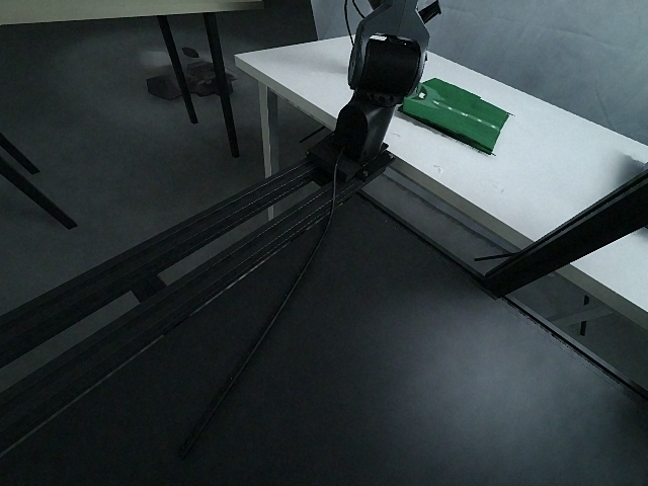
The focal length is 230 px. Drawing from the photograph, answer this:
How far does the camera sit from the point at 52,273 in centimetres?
95.4

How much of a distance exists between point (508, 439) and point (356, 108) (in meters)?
0.44

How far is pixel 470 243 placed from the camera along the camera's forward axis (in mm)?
1388

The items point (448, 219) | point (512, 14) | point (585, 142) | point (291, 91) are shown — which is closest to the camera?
point (291, 91)

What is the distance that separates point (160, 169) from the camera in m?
1.37

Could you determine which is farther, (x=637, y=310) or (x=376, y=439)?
(x=637, y=310)

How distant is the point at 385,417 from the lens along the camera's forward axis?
0.781 feet

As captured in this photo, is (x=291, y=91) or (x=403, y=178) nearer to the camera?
(x=291, y=91)

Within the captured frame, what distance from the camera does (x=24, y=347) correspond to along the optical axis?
0.23 metres

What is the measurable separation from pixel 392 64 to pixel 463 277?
31.8cm

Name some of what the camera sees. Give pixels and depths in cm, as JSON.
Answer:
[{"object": "green folded garment", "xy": [432, 108], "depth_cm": 56.4}]

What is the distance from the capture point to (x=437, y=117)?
1.763ft

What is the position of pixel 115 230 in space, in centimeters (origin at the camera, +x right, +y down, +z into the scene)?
(-98.6, -6.0, 110.5)

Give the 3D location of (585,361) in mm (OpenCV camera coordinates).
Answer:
(347, 158, 310)

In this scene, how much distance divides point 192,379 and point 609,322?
190.4cm

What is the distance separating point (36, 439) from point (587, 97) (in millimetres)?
1528

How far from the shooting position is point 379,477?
0.21 meters

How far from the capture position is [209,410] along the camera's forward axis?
21.8 cm
